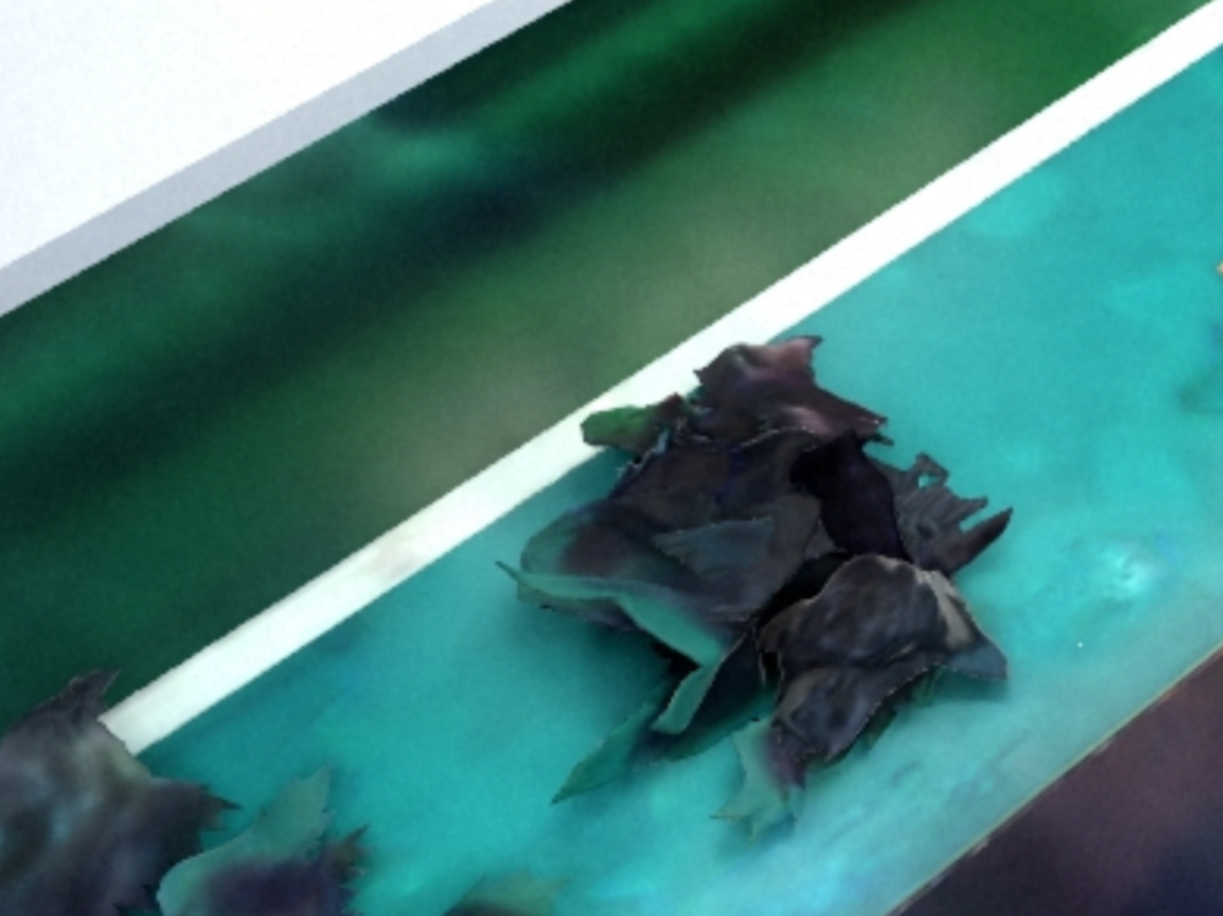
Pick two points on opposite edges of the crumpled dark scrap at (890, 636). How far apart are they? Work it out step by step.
Real size ~ 14.1 cm
Opposite edges: (778, 687), (967, 602)
Size in the image = sqrt((967 - 778)**2 + (687 - 602)**2) = 207 px
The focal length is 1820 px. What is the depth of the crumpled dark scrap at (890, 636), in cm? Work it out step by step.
Distance = focal length * real size / size in the image = 1820 * 14.1 / 207 = 124.0 cm
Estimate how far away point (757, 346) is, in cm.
136.1
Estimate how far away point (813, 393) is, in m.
1.32
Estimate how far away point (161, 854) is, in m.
1.18
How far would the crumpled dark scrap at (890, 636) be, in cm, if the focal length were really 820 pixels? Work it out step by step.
Distance = focal length * real size / size in the image = 820 * 14.1 / 207 = 55.9 cm
